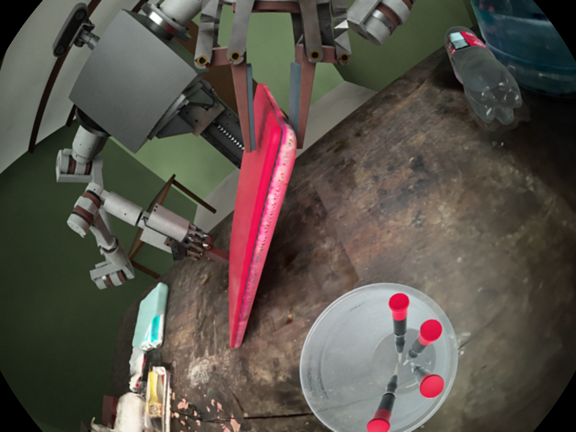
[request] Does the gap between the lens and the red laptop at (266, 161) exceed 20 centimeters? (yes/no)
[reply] no
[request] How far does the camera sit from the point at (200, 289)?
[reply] around 51.9 centimeters
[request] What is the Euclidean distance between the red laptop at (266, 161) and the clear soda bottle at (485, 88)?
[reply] around 31.6 centimeters
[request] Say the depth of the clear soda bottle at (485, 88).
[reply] around 18.4 centimeters
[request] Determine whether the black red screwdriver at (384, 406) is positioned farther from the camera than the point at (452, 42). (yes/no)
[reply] no
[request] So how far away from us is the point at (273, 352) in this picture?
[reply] around 29.2 centimeters
